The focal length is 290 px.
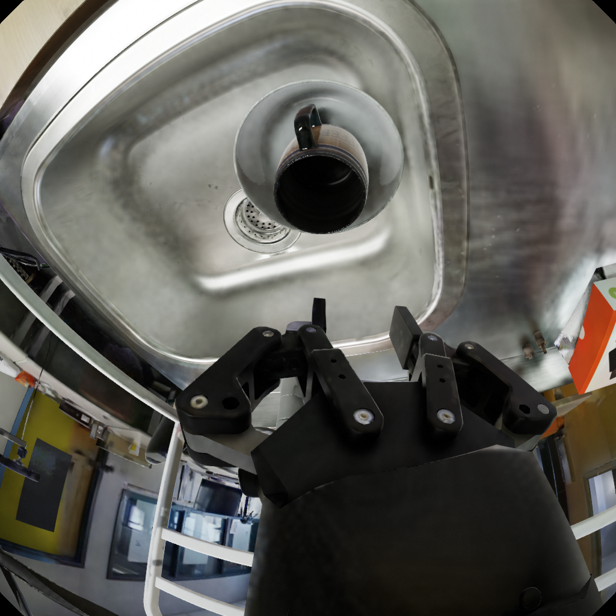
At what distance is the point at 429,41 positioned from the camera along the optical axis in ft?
0.373

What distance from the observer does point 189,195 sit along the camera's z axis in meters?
0.369

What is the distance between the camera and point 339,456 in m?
0.067

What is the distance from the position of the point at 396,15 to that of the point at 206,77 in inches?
8.86

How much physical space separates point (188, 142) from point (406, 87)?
276 mm

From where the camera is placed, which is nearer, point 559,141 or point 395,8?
point 395,8

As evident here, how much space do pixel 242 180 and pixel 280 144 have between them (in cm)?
7.2

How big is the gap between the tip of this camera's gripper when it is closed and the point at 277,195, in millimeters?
157

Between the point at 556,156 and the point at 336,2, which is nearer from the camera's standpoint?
the point at 336,2

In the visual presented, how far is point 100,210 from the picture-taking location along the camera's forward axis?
32.2 cm

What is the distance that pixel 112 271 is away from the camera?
343mm

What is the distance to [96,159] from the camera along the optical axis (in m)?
0.283

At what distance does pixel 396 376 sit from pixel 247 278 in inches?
11.25

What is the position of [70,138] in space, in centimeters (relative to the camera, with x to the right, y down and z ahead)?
(-21.3, -15.2, 16.4)

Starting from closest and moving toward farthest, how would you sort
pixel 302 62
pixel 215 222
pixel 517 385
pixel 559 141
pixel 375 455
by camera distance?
pixel 375 455 < pixel 517 385 < pixel 559 141 < pixel 302 62 < pixel 215 222

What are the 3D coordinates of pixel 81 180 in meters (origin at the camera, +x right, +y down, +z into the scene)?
(-0.301, -0.169, 0.275)

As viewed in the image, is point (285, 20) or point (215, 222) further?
point (215, 222)

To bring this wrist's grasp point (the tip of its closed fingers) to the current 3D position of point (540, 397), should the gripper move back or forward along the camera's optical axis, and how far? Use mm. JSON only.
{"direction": "back", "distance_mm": 89}

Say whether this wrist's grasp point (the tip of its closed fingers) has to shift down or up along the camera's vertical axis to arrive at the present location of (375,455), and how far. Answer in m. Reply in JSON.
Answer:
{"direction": "down", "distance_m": 0.034}

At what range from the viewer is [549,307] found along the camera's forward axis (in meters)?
0.280

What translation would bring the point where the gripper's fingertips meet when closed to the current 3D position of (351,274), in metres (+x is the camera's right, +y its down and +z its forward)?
(0.033, -0.054, 0.245)

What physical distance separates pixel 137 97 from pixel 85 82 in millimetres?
69

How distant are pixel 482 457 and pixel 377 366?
36.8cm

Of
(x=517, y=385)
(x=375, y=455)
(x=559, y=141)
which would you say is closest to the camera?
(x=375, y=455)

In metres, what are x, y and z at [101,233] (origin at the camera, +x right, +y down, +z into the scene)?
(-0.291, -0.105, 0.326)

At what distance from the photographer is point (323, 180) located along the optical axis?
33.4 centimetres

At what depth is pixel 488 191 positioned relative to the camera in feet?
0.626
